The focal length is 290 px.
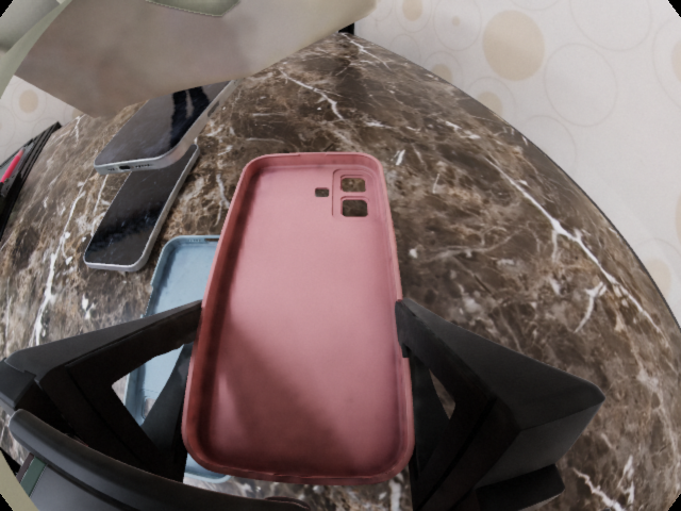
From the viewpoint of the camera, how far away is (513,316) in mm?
162

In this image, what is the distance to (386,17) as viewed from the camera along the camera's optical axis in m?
0.442

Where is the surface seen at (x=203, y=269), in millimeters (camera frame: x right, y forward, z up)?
(-91, 175, -10)

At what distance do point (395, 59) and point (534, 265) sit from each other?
1.367 ft

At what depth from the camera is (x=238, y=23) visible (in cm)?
1.2

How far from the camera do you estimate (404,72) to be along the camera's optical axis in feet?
1.210

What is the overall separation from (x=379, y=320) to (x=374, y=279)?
18 mm

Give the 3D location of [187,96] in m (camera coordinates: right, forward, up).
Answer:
(-0.100, 0.149, 0.104)

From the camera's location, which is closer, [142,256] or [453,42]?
[142,256]

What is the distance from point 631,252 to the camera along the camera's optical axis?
0.193 meters

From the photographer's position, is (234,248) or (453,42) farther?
(453,42)

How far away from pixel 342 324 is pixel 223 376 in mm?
48

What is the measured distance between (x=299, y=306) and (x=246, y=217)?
0.055 metres

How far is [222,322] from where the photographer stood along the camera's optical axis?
10.2cm

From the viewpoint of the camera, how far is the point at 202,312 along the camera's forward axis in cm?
9.5

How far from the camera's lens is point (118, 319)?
0.154 m

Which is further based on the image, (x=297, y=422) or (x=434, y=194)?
(x=434, y=194)

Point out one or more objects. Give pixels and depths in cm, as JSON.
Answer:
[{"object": "black phone", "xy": [118, 227], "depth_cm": 18.6}, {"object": "pink phone case", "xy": [273, 320], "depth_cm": 10.3}]
